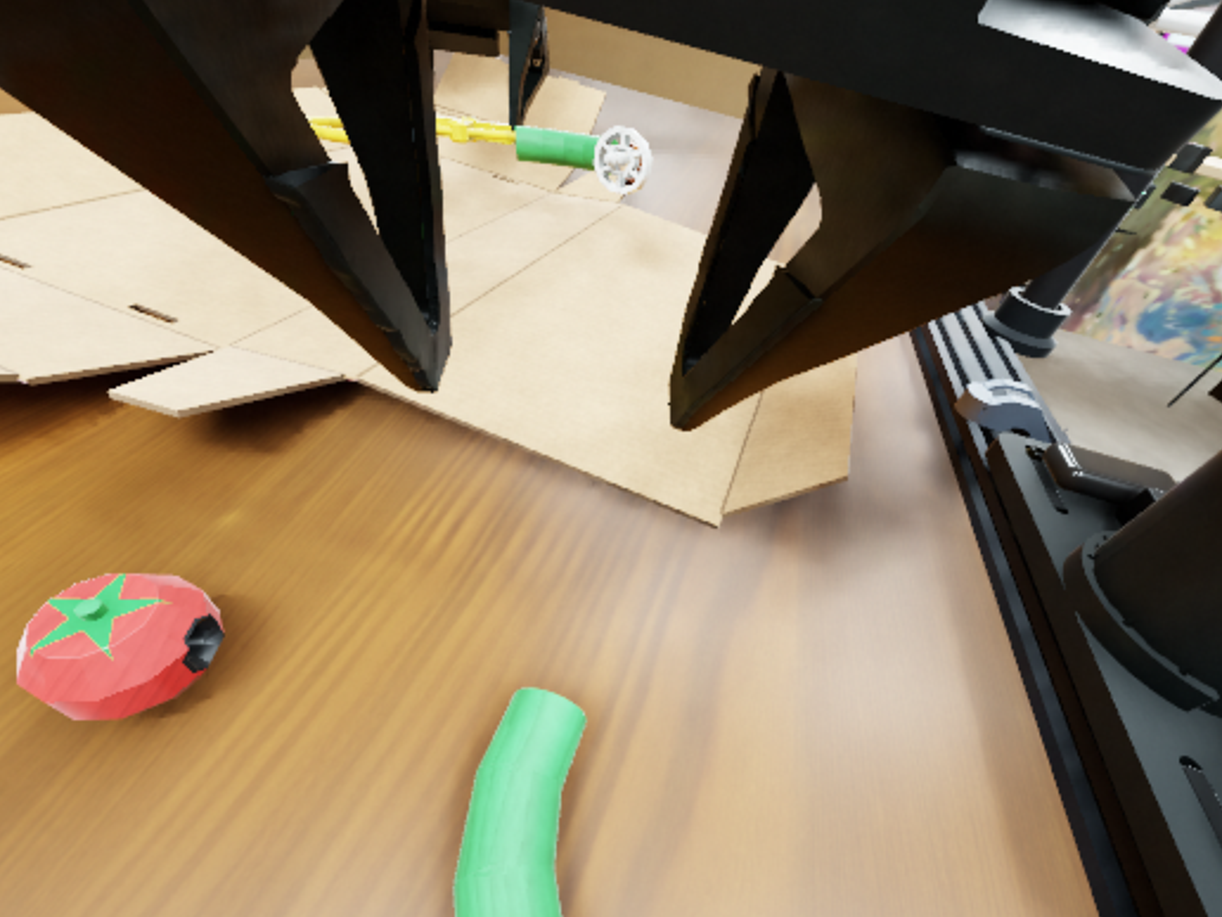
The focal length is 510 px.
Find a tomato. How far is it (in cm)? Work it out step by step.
Pixel: (81, 657)
Opposite edges: (120, 573), (120, 717)
Size in the image = 717 - 573 = 144 px
Physical size: about 3.4 cm
Depth = focal length * physical size / size in the image = 510 * 3.4 / 144 = 12.0 cm
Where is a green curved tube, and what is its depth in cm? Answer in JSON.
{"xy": [496, 913], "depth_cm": 9.9}
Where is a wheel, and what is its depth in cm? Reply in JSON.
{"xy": [624, 131], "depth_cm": 28.9}
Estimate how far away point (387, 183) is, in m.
0.083
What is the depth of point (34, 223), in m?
0.270
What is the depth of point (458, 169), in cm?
45.2
